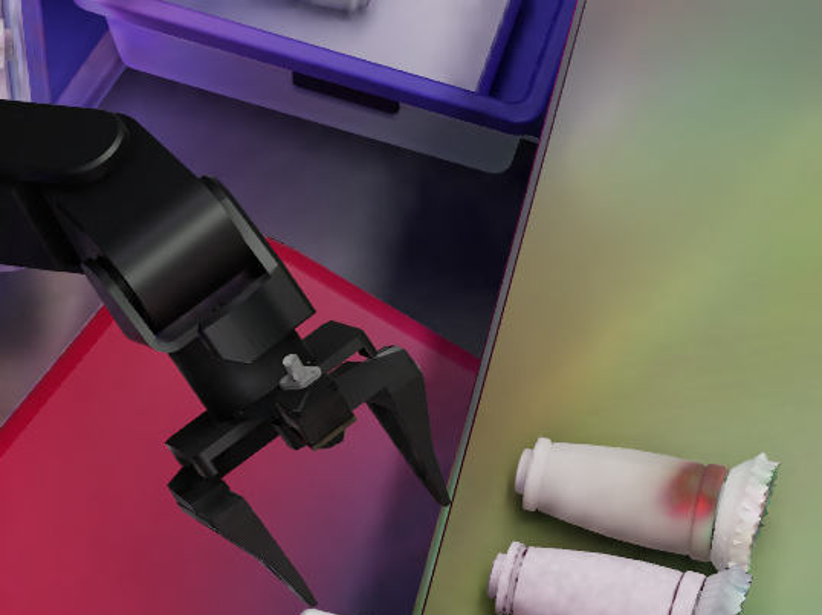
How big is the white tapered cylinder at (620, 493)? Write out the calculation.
Physical size ≈ 10.5 cm
Edges: (516, 471), (714, 513)
Size in pixels = √((714 − 516)² + (513 − 471)²) = 202 px
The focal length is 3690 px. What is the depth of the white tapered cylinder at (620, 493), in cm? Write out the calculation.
Distance = focal length × physical size / size in pixels = 3690 × 10.5 / 202 = 191.8 cm
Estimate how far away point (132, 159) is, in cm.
175.2
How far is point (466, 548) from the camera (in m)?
1.882
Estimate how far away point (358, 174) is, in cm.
277.7
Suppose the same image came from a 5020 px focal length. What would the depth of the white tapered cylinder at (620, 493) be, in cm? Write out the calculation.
Distance = focal length × physical size / size in pixels = 5020 × 10.5 / 202 = 260.9 cm
